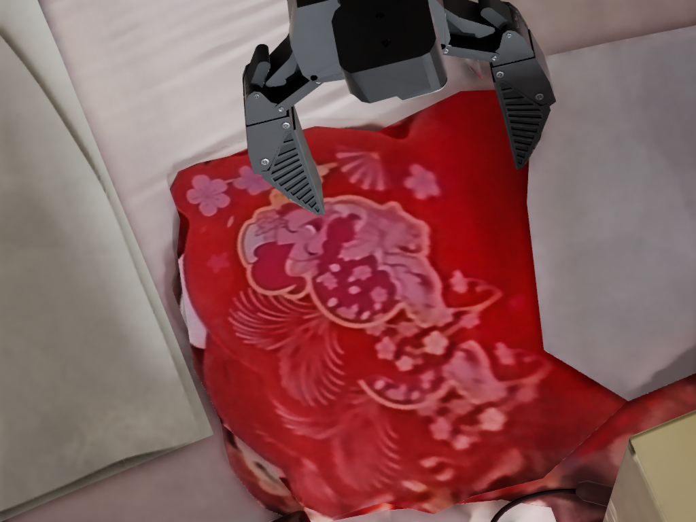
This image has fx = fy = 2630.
### At what distance from the camera does the black cables at pixel (594,494) appear in feet?
About 4.9 ft

### Is the spot at (631,122) at less than 3 ft from the camera? Reply YES or NO.
NO

### How far away from the viewer does the spot at (286,436) sit in feet?
About 5.0 ft

### camera to the spot at (237,329) distance pls
I need it in feet.
About 5.1 ft

### How far away does the spot at (211,315) sit from the point where this was shot in feet?
About 5.1 ft

### What depth does the camera see the spot at (238,215) at in feet?
About 5.2 ft

### The spot at (37,294) — depth in feet?
About 5.1 ft

